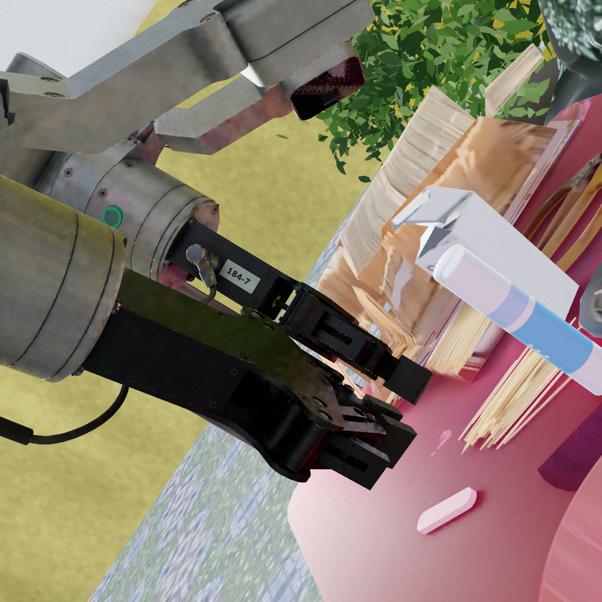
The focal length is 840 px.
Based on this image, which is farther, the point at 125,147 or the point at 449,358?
the point at 449,358

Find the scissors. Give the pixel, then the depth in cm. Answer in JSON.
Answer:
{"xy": [568, 214], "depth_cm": 56.9}

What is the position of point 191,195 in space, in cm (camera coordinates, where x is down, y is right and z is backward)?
(-5.5, -5.8, -44.0)

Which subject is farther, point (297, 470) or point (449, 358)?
point (449, 358)

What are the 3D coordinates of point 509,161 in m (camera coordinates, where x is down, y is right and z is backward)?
(-0.110, 0.164, -0.669)

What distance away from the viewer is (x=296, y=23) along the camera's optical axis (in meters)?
0.247

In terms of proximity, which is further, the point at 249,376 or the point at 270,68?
the point at 249,376

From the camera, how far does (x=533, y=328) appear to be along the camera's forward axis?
40.4 cm

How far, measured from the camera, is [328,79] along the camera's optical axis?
441 mm

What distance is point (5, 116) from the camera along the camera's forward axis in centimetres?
26.5

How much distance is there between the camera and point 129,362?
0.905 feet

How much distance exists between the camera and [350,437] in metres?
0.303

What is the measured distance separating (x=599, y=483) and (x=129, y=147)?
0.940ft

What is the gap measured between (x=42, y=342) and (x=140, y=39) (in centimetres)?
9.8

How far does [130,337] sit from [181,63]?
8.8 cm

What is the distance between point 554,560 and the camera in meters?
0.314

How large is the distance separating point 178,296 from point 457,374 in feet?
0.967

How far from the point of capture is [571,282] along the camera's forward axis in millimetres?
507
